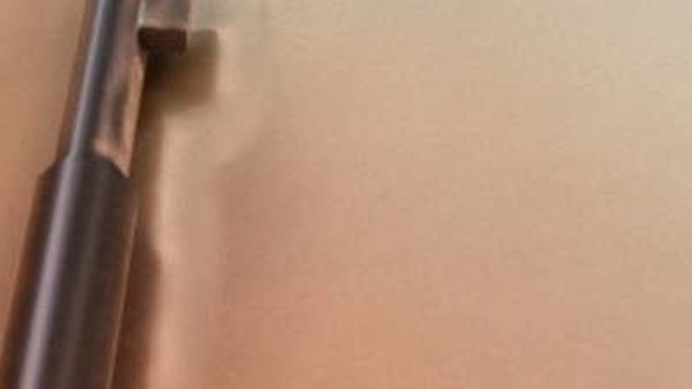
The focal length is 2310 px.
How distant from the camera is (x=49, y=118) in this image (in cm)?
26.8

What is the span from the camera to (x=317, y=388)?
229mm

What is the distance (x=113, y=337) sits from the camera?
0.234 meters

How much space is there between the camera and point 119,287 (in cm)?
23.9

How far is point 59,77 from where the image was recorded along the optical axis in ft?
0.897

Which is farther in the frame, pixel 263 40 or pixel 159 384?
pixel 263 40

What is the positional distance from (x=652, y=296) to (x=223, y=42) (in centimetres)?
7.4

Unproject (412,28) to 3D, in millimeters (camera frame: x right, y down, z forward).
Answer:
(8, -19, 263)

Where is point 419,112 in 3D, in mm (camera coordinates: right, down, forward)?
(8, -9, 253)

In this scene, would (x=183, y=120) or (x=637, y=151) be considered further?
(x=183, y=120)

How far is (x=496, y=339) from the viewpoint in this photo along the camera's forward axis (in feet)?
0.739

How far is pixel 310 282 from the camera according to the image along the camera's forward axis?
0.240 metres

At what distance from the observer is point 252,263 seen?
245 mm

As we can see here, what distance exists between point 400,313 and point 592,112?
3.0cm

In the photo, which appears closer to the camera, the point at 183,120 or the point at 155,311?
the point at 155,311

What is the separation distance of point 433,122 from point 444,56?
0.010 meters

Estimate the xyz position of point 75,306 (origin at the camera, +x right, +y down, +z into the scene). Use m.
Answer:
(-0.027, 0.011, 0.231)

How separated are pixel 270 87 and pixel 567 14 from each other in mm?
36

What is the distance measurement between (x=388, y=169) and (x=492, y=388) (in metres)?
0.036

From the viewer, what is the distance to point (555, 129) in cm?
24.2
